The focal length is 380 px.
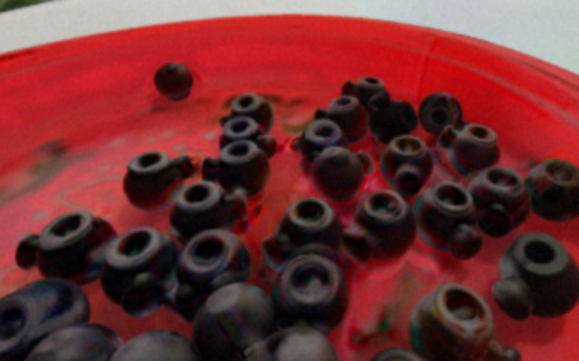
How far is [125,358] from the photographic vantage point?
2.90 inches

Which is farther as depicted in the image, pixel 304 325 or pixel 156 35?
pixel 156 35

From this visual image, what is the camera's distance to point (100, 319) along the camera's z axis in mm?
101

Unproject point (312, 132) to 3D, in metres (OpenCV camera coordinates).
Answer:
(0.009, -0.017, 0.123)

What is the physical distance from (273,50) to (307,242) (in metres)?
0.13

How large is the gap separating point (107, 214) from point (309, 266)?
0.07 metres

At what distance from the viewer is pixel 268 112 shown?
0.14 m

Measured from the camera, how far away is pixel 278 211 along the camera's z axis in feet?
0.39

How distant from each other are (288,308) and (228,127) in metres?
0.07

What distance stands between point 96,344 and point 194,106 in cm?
11.7

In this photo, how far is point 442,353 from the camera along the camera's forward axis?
69 mm

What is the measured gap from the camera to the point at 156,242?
9.4 centimetres

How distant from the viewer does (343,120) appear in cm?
13.0

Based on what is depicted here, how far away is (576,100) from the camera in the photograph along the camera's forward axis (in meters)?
0.11

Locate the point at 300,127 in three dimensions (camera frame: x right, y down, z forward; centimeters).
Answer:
(0.7, -2.3, 15.4)

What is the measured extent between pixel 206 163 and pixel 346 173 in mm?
42

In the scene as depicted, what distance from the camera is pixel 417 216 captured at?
0.10m

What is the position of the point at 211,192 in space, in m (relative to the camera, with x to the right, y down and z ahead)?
(-0.018, 0.001, 0.105)

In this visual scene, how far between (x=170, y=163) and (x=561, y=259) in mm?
103
